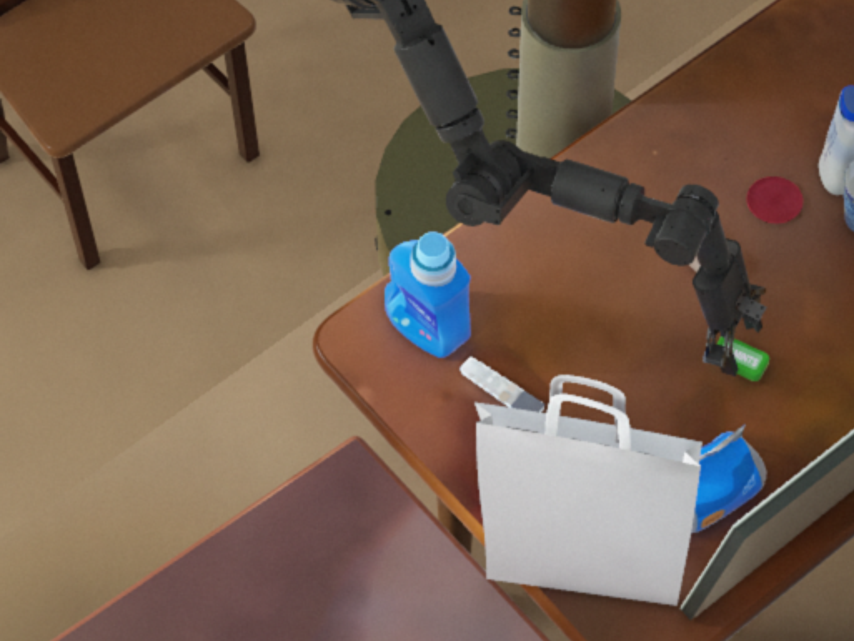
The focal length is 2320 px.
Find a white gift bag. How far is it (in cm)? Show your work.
Location: (596, 491)
Opposite edges: (478, 470), (695, 500)
Span in the image = √((695 − 478)² + (500 − 470)²) = 219 px
Physical span ≈ 29.3 cm
Depth = focal length × physical span ÷ span in the image = 2320 × 29.3 ÷ 219 = 310.4 cm
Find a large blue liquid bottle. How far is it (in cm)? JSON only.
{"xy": [430, 302], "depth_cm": 334.0}
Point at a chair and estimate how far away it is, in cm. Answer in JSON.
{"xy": [135, 17], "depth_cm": 423.1}
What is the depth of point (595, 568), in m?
3.223
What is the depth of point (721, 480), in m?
3.294
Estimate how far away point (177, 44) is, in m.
4.202
